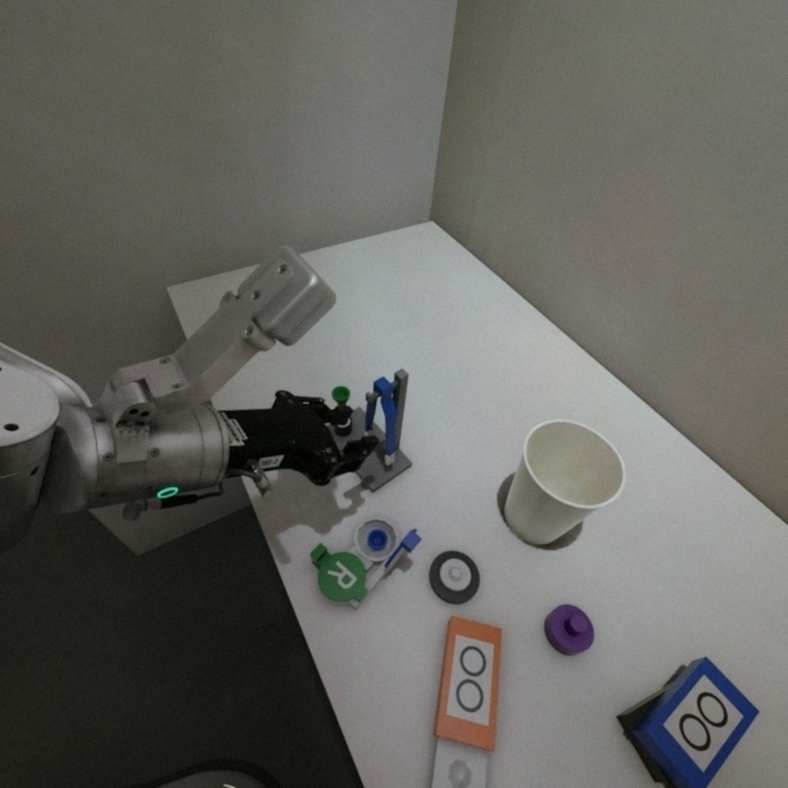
### Planning a pinch grasp: is the white container located at (572, 475) narrower than the 5 centimetres finger gap?
no

### If I'm looking through this camera, how far away is the lidded container located at (342, 575)? In cm, please.
39.9

### What would a ruler say the white container located at (572, 475) is, lengthwise? In cm, please.
12.2

### need width of the purple cylinder
In cm, please.
4.1

